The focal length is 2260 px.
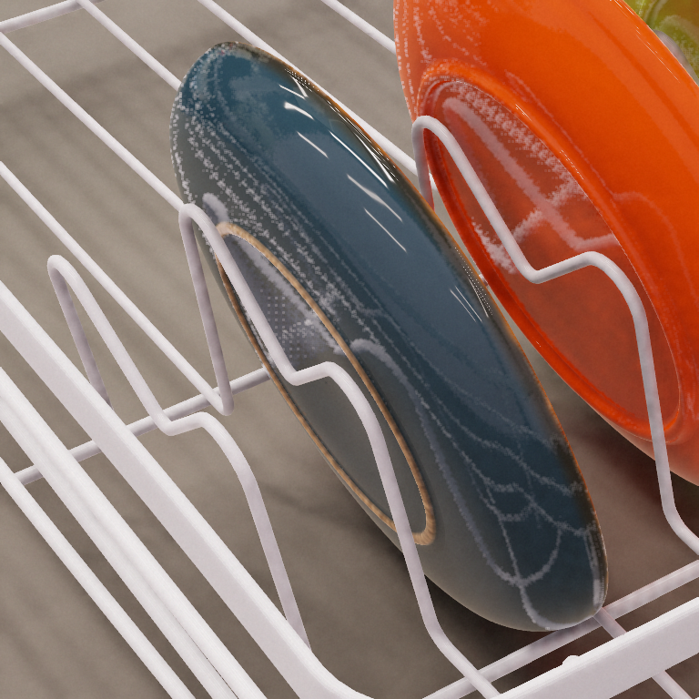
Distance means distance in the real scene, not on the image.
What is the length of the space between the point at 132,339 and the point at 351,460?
12.0 centimetres

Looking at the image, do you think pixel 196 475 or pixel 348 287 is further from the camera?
pixel 196 475

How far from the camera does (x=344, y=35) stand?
706 mm

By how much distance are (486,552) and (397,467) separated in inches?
1.10

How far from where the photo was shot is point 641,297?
17.82 inches

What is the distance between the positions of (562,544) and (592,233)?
6.9 centimetres

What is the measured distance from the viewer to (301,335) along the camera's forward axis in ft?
1.509

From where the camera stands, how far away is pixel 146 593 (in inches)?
17.04

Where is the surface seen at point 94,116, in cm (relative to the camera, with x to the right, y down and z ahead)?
(-7.6, -6.9, 67.3)

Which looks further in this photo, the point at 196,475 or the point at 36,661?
the point at 196,475

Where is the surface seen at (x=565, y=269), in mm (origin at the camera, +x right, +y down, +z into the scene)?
(44, -16, 463)

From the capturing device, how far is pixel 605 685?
0.334 metres

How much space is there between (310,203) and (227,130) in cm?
3.0

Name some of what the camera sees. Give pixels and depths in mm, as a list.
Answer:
- white wire dish rack (117,539): 405 mm

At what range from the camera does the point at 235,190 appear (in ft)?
1.444

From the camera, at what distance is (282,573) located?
1.399 ft

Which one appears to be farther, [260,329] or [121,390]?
[121,390]

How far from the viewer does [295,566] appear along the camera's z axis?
1.698 ft
